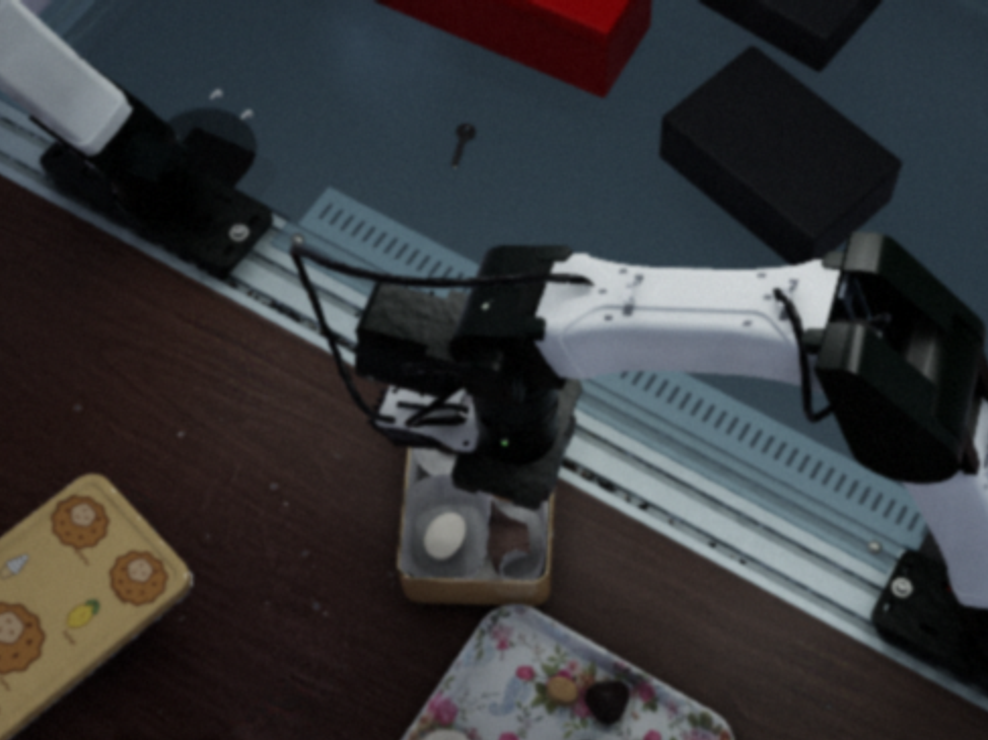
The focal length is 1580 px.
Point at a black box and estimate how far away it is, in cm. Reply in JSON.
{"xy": [788, 169], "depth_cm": 135.4}
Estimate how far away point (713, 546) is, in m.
1.268
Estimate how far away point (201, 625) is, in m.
1.208
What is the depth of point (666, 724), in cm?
119.4
